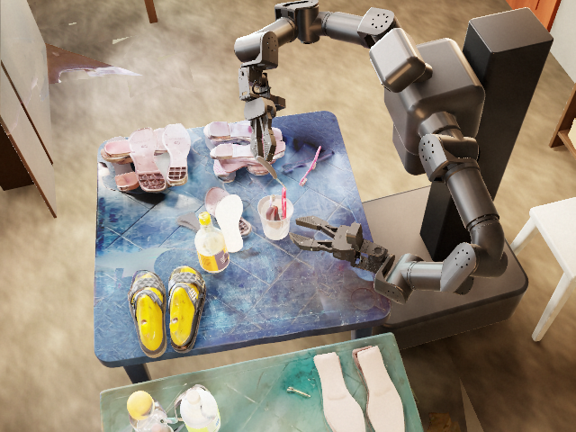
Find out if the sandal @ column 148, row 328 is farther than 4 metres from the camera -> No.
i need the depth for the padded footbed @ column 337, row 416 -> Approx. 1.73 metres.
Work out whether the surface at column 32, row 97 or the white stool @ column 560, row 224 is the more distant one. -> The surface at column 32, row 97.
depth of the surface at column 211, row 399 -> Approx. 1.64 metres.
